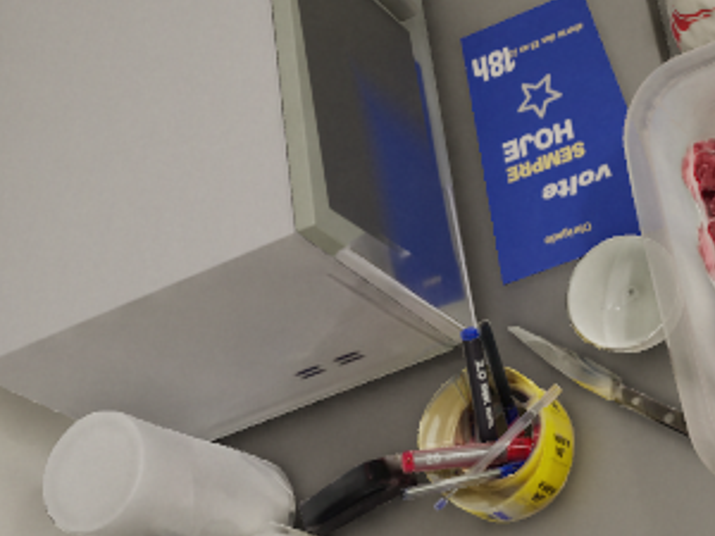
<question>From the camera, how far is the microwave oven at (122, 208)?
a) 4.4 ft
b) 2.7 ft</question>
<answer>a</answer>
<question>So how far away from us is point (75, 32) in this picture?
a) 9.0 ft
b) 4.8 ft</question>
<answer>b</answer>
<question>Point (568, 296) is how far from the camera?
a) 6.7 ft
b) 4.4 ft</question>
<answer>b</answer>
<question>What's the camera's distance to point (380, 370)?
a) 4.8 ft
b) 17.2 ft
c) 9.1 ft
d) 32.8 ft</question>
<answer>a</answer>
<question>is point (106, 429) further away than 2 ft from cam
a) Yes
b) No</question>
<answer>a</answer>
